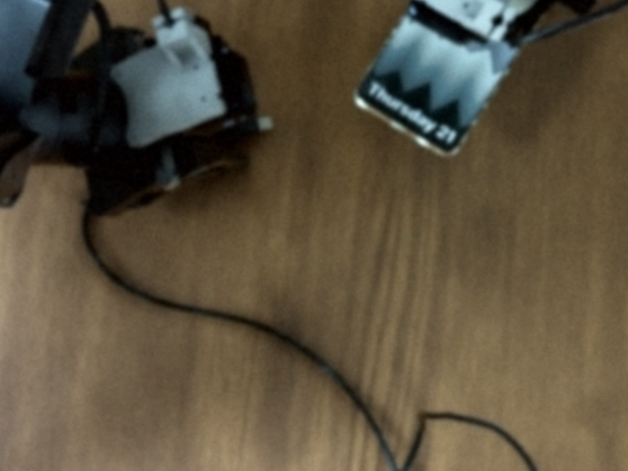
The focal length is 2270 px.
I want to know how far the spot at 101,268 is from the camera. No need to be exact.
1.4 meters

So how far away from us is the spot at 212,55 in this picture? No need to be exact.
1.3 meters

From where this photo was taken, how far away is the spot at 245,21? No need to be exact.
1.5 meters

